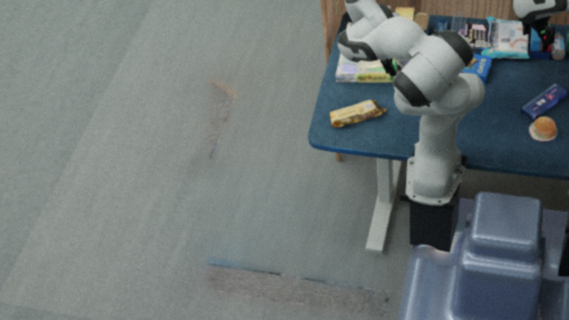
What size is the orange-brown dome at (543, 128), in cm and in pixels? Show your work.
Physical size ≈ 9.0 cm
Opposite edges: (529, 128), (557, 128)
Size in pixels = 557 - 529 = 28 px
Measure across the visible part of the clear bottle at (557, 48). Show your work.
Physical size ≈ 9.2 cm
Opposite edges: (557, 34), (557, 59)
Size in pixels = 59 - 34 = 25 px
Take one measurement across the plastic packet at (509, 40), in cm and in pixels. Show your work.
Physical size ≈ 14.6 cm
Opposite edges: (488, 37), (527, 43)
Size in pixels = √((527 - 488)² + (43 - 37)²) = 39 px
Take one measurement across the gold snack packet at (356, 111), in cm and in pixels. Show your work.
Physical size ≈ 17.6 cm
Opposite edges: (331, 120), (379, 105)
Size in pixels = √((379 - 331)² + (120 - 105)²) = 50 px
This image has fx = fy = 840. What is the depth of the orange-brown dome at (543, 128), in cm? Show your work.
Distance = focal length · physical size / size in pixels = 840 · 9.0 / 28 = 270.0 cm
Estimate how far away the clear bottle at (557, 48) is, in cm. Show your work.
Distance = focal length · physical size / size in pixels = 840 · 9.2 / 25 = 309.1 cm
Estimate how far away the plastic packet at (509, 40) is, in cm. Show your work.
Distance = focal length · physical size / size in pixels = 840 · 14.6 / 39 = 314.5 cm
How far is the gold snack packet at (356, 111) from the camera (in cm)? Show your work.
Distance = focal length · physical size / size in pixels = 840 · 17.6 / 50 = 295.7 cm
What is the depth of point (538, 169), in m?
2.659
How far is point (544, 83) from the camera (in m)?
2.890
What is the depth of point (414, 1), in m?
4.048
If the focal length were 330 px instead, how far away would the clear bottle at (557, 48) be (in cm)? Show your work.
Distance = focal length · physical size / size in pixels = 330 · 9.2 / 25 = 121.4 cm
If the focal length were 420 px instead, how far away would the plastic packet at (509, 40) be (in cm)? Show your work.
Distance = focal length · physical size / size in pixels = 420 · 14.6 / 39 = 157.2 cm
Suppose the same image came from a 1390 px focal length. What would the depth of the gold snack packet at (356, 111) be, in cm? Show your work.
Distance = focal length · physical size / size in pixels = 1390 · 17.6 / 50 = 489.3 cm
